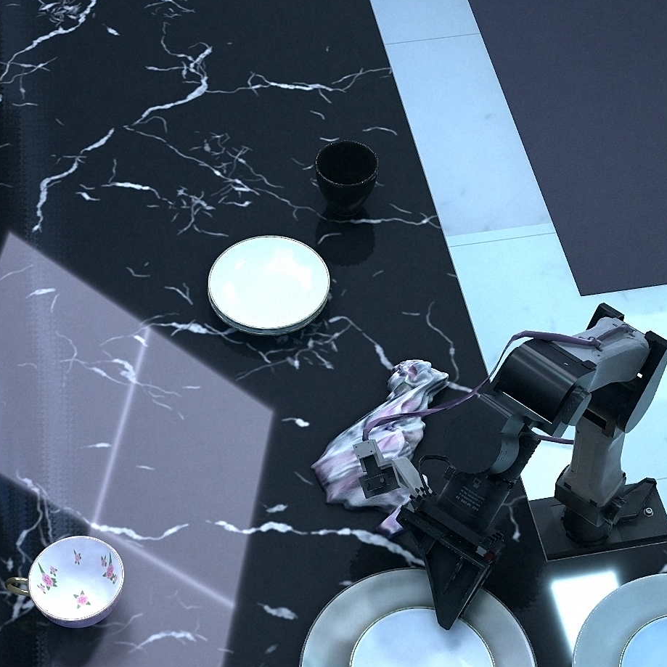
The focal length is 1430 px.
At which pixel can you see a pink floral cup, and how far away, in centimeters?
(63,580), 145.3 centimeters

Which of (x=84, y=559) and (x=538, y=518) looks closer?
(x=84, y=559)

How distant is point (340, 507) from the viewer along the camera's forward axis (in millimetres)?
1534

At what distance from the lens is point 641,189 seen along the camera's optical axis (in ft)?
9.78

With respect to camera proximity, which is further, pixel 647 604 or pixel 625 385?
pixel 625 385

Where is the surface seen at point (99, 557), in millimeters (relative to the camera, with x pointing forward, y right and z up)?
(1450, -237, -227)

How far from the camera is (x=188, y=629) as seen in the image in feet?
4.74

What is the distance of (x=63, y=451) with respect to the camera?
1.57 metres

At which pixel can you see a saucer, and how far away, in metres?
(252, 281), 1.708 metres

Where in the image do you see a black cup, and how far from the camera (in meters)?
[350, 175], 1.806 meters

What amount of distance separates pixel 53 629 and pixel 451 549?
16.18 inches

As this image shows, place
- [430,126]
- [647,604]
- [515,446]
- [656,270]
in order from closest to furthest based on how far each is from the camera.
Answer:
1. [515,446]
2. [647,604]
3. [656,270]
4. [430,126]

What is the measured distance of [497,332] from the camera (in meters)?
2.75

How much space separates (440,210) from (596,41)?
64.9 centimetres

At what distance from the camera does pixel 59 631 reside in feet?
4.73

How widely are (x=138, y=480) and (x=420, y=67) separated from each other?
73.49 inches

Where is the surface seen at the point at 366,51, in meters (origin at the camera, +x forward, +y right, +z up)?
(1.990, 0.045, 0.391)

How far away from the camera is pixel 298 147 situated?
1.87 metres

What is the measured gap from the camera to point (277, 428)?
1.60 meters

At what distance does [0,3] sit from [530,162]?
1329mm
